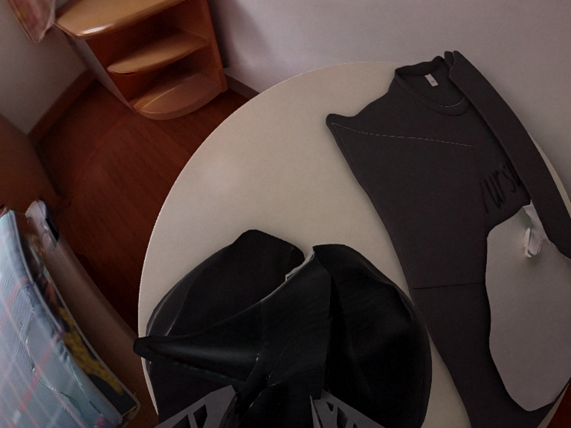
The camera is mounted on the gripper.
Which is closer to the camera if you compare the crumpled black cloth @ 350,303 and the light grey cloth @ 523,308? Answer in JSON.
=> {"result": "crumpled black cloth"}
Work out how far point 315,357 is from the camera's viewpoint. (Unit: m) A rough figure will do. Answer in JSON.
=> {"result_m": 0.09}
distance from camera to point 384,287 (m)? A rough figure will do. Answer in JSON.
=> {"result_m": 0.11}
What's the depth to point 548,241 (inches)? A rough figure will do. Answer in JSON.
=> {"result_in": 10}
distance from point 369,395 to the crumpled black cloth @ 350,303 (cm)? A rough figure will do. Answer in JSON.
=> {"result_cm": 4}
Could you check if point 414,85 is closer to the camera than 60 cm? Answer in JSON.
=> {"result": true}
